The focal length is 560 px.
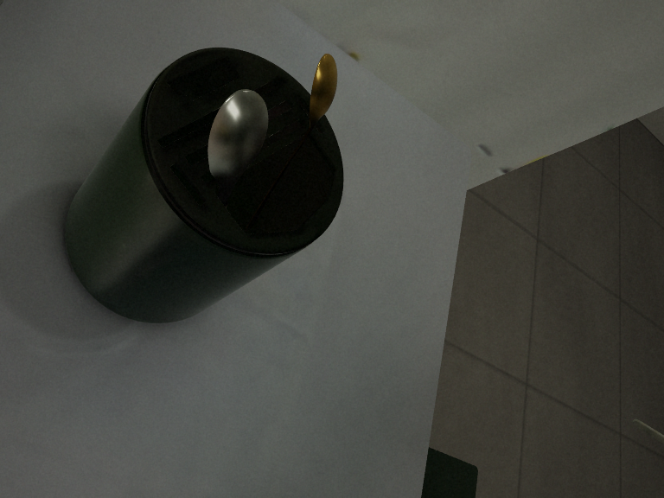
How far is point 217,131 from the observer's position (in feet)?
0.945

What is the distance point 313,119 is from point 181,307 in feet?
0.630

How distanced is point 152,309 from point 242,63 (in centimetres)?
21.1

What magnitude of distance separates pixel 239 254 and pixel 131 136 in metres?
0.096

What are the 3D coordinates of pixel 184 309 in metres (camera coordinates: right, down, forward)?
(-0.122, 0.050, 0.461)

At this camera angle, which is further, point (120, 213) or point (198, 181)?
point (120, 213)

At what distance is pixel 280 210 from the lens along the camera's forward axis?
47.2 centimetres

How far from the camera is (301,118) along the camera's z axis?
15.52 inches

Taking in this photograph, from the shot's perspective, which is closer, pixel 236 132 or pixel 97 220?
pixel 236 132

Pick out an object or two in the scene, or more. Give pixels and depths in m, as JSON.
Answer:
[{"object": "gold spoon", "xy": [322, 76], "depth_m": 0.341}]

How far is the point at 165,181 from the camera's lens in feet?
1.052

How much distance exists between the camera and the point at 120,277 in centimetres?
42.0

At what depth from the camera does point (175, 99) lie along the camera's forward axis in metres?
0.338

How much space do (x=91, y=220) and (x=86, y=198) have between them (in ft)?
0.070

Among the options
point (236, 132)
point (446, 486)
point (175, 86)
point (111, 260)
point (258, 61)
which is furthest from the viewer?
point (446, 486)

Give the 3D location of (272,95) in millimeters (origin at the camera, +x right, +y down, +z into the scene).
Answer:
(-41, -106, 384)

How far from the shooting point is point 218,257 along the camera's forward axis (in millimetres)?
350

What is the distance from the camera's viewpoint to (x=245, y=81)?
373 millimetres
